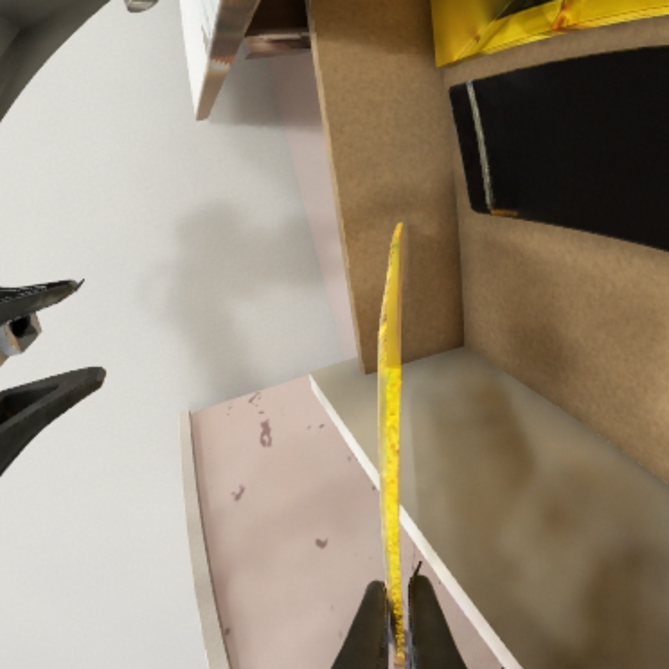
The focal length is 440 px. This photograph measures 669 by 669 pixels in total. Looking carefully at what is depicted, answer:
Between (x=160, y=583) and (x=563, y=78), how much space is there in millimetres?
1075

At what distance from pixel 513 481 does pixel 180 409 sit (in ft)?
2.156

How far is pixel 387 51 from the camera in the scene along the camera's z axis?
22.2 cm

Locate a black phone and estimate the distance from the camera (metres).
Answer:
(642, 155), 0.124 metres

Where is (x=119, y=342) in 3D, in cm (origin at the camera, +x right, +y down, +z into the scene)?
(-35.1, 0.7, 65.9)

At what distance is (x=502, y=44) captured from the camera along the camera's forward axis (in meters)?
0.171

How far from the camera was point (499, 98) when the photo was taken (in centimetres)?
18.8

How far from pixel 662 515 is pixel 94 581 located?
1045 mm

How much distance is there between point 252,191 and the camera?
65.7 cm

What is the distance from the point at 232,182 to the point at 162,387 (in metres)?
0.354

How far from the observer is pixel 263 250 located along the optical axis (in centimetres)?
69.3

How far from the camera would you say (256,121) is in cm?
62.1

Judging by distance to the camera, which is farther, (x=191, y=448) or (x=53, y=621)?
(x=53, y=621)

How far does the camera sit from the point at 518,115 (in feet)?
0.589

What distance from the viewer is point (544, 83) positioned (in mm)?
157

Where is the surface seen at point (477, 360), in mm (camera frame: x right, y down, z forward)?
(96, 17, 285)

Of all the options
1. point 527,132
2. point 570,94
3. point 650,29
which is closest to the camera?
point 650,29

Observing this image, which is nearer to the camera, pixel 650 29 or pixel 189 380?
pixel 650 29
